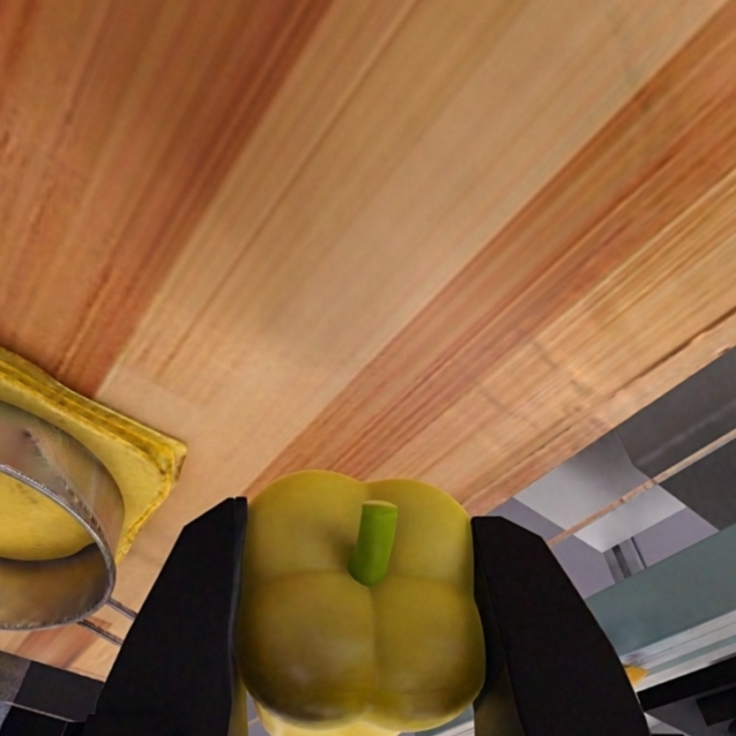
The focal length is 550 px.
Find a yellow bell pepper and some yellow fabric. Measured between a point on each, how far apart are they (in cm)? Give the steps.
Yellow bell pepper: at (346, 557), depth: about 9.5 cm
Yellow fabric: at (136, 451), depth: about 18.4 cm
Gap in the image plane: about 7.0 cm
Depth gap = 18.4 - 9.5 = 8.9 cm
Straight-line distance = sqrt(gap in the image plane^2 + depth gap^2) = sqrt(7.0^2 + 8.9^2) = 11.3 cm
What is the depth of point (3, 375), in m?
0.163
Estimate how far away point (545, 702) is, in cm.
7.2
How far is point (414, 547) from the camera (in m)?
0.096
